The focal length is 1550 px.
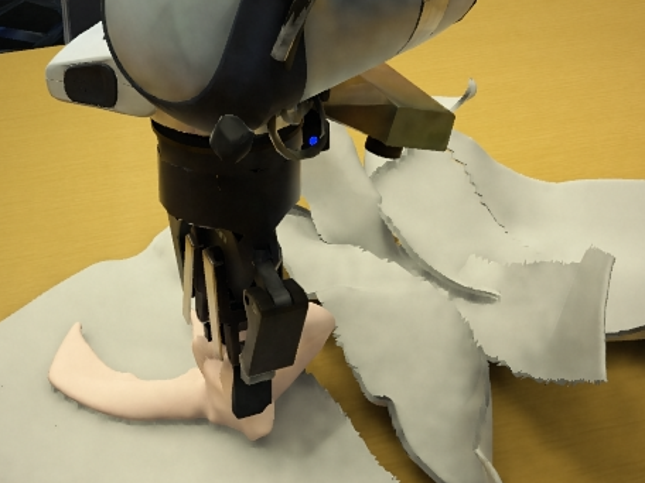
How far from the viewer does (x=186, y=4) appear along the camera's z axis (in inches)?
23.28

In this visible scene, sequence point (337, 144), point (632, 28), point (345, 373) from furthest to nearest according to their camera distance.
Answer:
point (632, 28) → point (337, 144) → point (345, 373)

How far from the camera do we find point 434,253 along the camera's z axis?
3.379 feet

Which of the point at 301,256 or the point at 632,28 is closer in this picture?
the point at 301,256

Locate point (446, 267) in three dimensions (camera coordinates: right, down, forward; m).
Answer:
(0.082, 0.017, 1.026)

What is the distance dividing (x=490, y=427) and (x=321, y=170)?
289mm

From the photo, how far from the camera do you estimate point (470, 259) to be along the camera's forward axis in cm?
103.3

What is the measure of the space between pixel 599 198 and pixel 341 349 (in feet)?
0.756

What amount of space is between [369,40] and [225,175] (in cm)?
15.8

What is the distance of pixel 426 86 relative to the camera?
4.373 ft

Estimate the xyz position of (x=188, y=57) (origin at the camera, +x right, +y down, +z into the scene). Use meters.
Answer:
(-0.051, -0.071, 0.599)

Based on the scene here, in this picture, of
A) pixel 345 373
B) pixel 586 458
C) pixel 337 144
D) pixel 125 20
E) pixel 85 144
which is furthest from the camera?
pixel 85 144

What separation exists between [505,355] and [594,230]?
7.48 inches

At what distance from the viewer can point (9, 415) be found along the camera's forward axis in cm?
91.0

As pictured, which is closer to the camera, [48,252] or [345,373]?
[345,373]

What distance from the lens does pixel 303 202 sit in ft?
3.767

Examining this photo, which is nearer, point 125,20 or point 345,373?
point 125,20

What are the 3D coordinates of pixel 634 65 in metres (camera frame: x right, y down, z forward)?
(0.275, -0.155, 1.365)

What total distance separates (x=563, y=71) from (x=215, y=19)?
0.811m

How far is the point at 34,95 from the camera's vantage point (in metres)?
1.334

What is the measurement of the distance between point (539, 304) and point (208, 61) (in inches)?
15.91

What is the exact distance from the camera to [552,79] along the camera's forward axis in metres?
1.341

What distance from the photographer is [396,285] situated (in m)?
0.971
